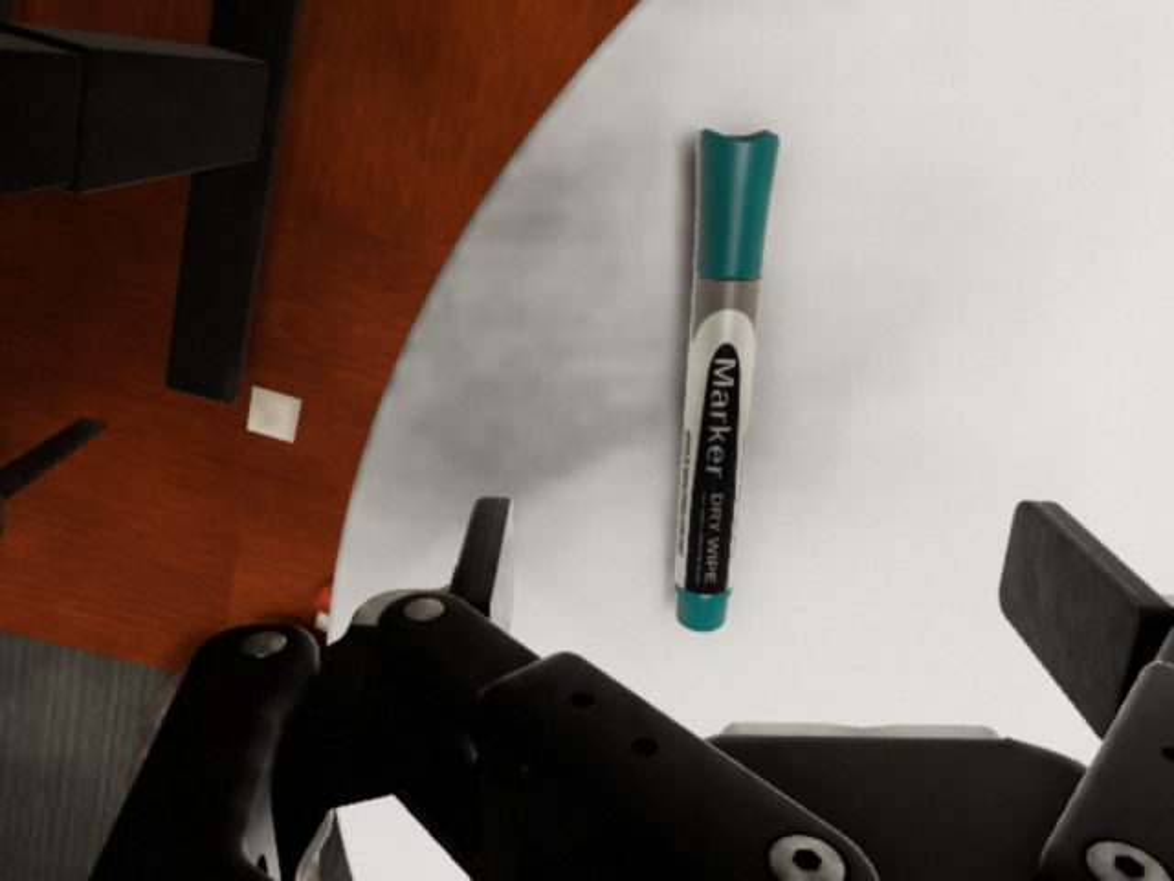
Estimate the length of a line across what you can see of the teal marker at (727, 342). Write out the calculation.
Actual size ≈ 12.6 cm
Endpoints: (712, 630), (739, 136)
Size in pixels = √((739 − 712)² + (630 − 136)²) = 495 px
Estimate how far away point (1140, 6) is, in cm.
20.7
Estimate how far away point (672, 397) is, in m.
0.24
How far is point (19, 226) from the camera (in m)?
0.95
